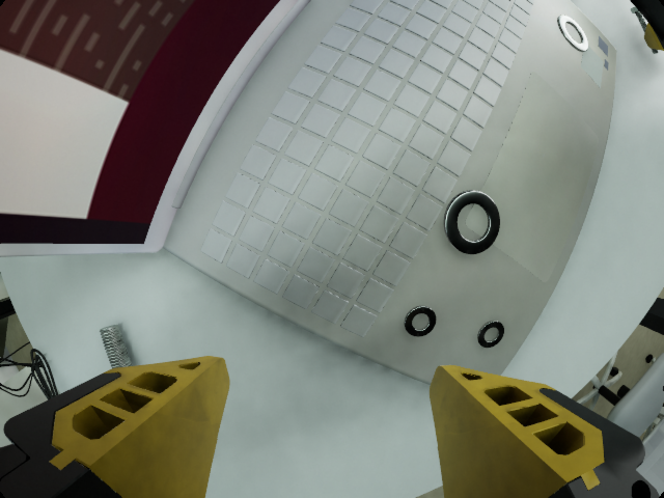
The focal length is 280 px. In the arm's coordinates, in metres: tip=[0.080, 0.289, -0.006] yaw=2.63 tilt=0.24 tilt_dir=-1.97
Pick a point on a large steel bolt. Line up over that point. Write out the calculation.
Large steel bolt: pixel (118, 358)
Where the gripper would land: (335, 308)
Error right in the picture ≈ -0.169 m
Error up in the picture ≈ -0.062 m
Picture right, in the arm's axes = (cos(yaw), sin(yaw)) = (cos(2.63), sin(2.63)) = (-0.872, 0.490)
Picture up, in the arm's axes = (-sin(yaw), cos(yaw)) = (-0.490, -0.872)
Move = error right × picture right + error up × picture up = -0.169 × (-0.872, 0.490) + (-0.062) × (-0.490, -0.872) = (0.178, -0.029) m
Goal = tip + move = (0.080, 0.289) + (0.178, -0.029) = (0.258, 0.260) m
Distance to move = √(0.178² + (-0.029)²) = 0.180 m
Lined up before moving (within 0.02 m)? 0.180 ≥ 0.02, so no
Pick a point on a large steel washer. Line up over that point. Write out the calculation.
Large steel washer: pixel (476, 246)
Where the gripper would land: (335, 308)
Error right in the picture ≈ 0.079 m
Error up in the picture ≈ 0.039 m
Picture right, in the arm's axes = (cos(yaw), sin(yaw)) = (cos(2.63), sin(2.63)) = (-0.872, 0.490)
Picture up, in the arm's axes = (-sin(yaw), cos(yaw)) = (-0.490, -0.872)
Move = error right × picture right + error up × picture up = 0.079 × (-0.872, 0.490) + 0.039 × (-0.490, -0.872) = (-0.088, 0.005) m
Goal = tip + move = (0.080, 0.289) + (-0.088, 0.005) = (-0.008, 0.294) m
Distance to move = √((-0.088)² + 0.005²) = 0.088 m
Lined up before moving (within 0.02 m)? 0.088 ≥ 0.02, so no
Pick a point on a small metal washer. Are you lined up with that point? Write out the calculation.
Small metal washer: pixel (424, 308)
Where the gripper would land: (335, 308)
Error right in the picture ≈ 0.052 m
Error up in the picture ≈ 0.002 m
Picture right, in the arm's axes = (cos(yaw), sin(yaw)) = (cos(2.63), sin(2.63)) = (-0.872, 0.490)
Picture up, in the arm's axes = (-sin(yaw), cos(yaw)) = (-0.490, -0.872)
Move = error right × picture right + error up × picture up = 0.052 × (-0.872, 0.490) + 0.002 × (-0.490, -0.872) = (-0.046, 0.024) m
Goal = tip + move = (0.080, 0.289) + (-0.046, 0.024) = (0.034, 0.313) m
Distance to move = √((-0.046)² + 0.024²) = 0.052 m
Lined up (within 0.02 m)? 0.052 ≥ 0.02, so no
